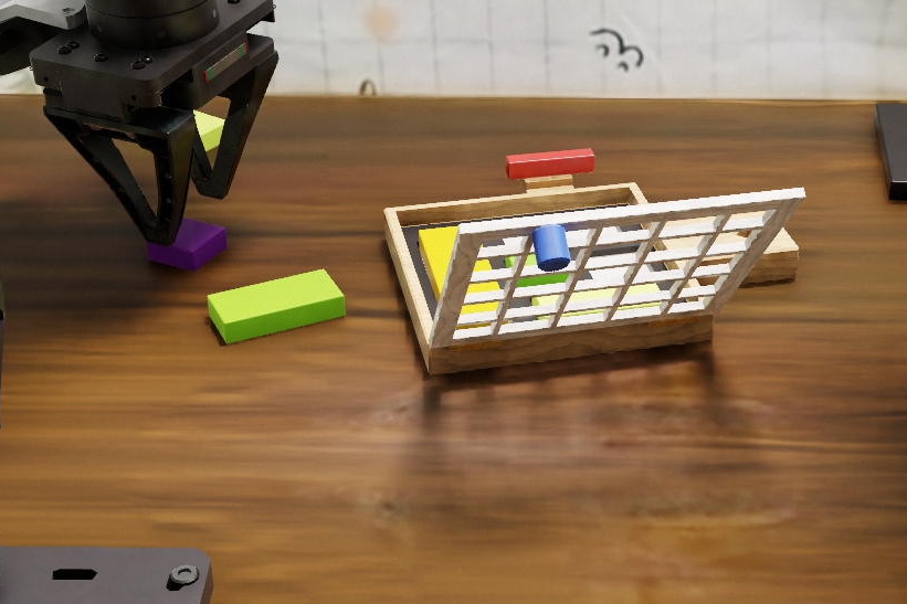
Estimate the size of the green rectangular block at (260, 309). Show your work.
Physical size ≈ 5.8 cm
Edge pixels: (212, 320), (340, 291)
Apparent size = sqrt((340 - 212)^2 + (320 - 291)^2) = 131 px
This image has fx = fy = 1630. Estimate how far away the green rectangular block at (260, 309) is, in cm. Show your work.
Depth = focal length * physical size / apparent size = 1630 * 5.8 / 131 = 72.2 cm
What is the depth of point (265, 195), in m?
0.85
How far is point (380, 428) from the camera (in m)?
0.67
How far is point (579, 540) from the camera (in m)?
0.61
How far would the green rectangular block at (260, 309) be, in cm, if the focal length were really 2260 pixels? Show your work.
Depth = focal length * physical size / apparent size = 2260 * 5.8 / 131 = 100.1 cm
